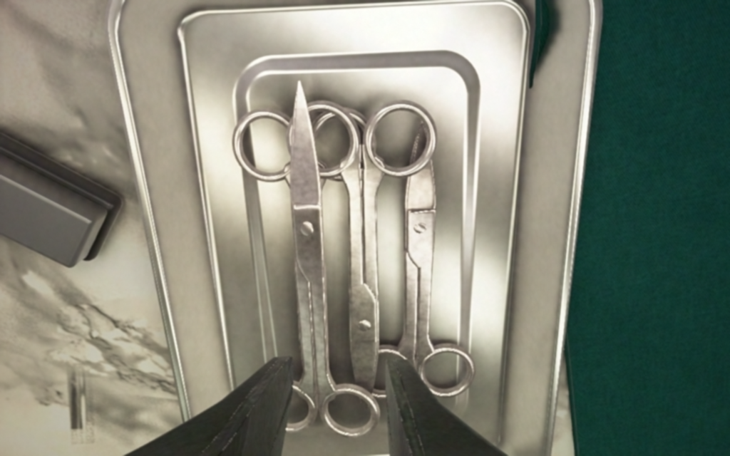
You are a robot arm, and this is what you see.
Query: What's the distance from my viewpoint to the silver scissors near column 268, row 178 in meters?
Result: 0.195 metres
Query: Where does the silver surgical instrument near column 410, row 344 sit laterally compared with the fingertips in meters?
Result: 0.027 metres right
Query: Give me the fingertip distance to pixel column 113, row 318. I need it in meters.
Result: 0.133 metres
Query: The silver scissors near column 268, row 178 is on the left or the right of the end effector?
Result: left
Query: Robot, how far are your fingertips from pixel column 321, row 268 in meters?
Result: 0.063 metres
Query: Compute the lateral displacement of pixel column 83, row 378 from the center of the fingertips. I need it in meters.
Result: 0.122 metres left
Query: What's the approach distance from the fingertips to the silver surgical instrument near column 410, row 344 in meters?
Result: 0.051 metres
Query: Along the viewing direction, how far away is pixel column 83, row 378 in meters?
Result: 0.233 metres
